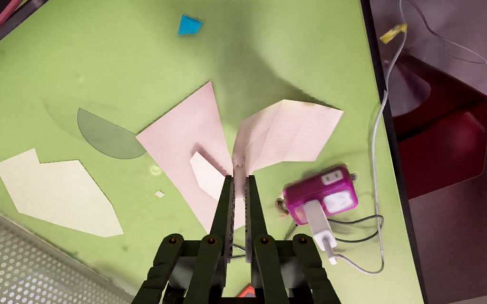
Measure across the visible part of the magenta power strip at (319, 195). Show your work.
Actual size: about 11.7 cm
Opposite edges: (279, 209), (353, 184)
Size in pixels = sqrt((353 - 279)^2 + (209 - 184)^2) = 78 px
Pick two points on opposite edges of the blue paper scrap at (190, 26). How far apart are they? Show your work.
Actual size: about 1.9 cm
Opposite edges: (179, 24), (198, 28)
Size in pixels = sqrt((198 - 179)^2 + (28 - 24)^2) = 19 px
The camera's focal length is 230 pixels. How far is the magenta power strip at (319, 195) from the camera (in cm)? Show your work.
Depth = focal length * actual size / size in pixels = 230 * 11.7 / 78 = 34.5 cm
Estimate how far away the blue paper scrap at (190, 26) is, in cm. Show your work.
Depth = focal length * actual size / size in pixels = 230 * 1.9 / 19 = 23.0 cm
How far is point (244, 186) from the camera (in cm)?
18.4
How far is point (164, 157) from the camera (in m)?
0.330
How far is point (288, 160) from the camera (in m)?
0.325
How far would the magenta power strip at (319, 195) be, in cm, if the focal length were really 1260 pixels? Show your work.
Depth = focal length * actual size / size in pixels = 1260 * 11.7 / 78 = 189.0 cm
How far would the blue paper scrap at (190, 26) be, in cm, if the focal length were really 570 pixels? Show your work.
Depth = focal length * actual size / size in pixels = 570 * 1.9 / 19 = 57.0 cm
